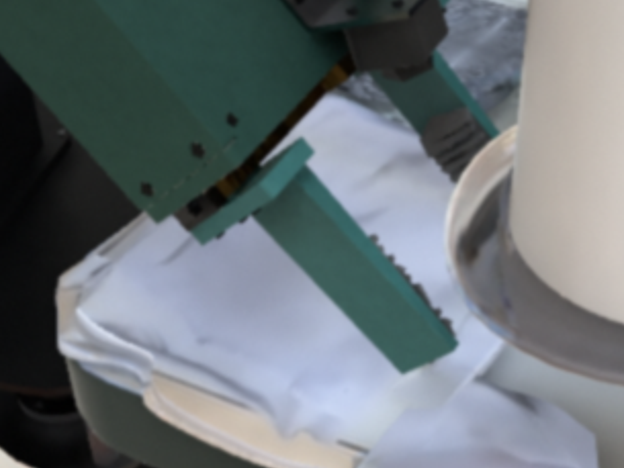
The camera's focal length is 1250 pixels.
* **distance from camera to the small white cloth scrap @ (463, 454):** 0.421m
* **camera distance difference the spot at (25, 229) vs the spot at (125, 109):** 0.749m
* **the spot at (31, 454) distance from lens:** 1.032m
